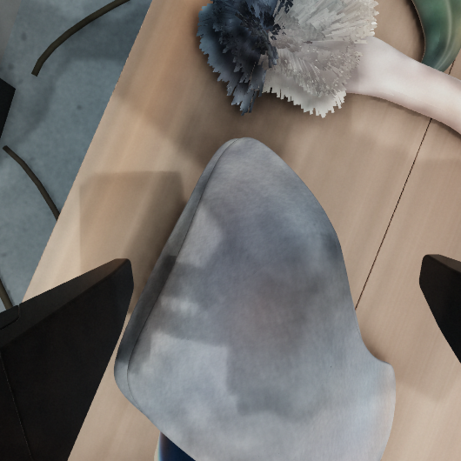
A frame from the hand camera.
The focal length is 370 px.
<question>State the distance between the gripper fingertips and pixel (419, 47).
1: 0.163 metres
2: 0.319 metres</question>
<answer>1</answer>
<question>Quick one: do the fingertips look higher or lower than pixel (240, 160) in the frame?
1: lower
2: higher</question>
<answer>1</answer>
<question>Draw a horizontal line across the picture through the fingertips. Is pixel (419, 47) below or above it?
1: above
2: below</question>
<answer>1</answer>
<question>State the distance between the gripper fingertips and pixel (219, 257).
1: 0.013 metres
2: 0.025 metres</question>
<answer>2</answer>
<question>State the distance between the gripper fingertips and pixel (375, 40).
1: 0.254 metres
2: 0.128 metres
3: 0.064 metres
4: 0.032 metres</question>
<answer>2</answer>
